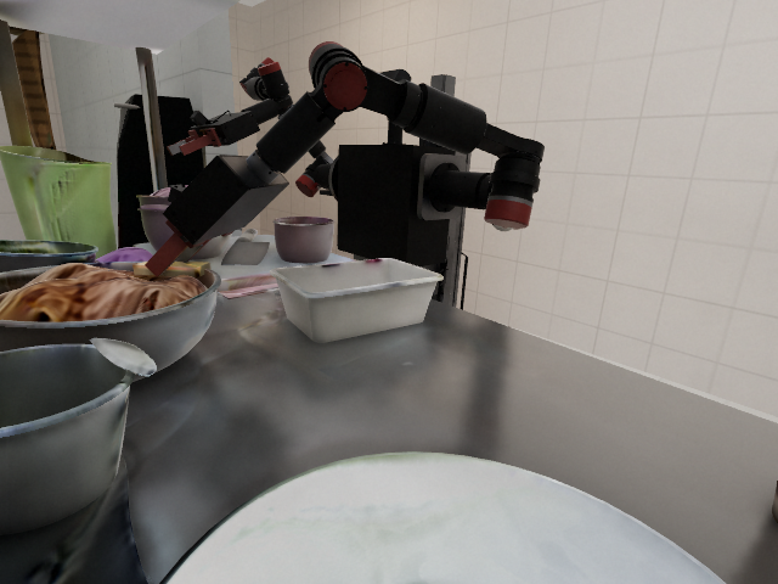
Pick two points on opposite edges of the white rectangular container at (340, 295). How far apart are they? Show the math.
Physical span ~ 21.3 cm
Edges: (284, 306), (432, 293)
Span in the image = sqrt((432 - 284)**2 + (306 - 293)**2) = 149 px
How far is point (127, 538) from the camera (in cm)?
25.5
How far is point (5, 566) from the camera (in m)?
0.234
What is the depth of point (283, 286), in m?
0.591
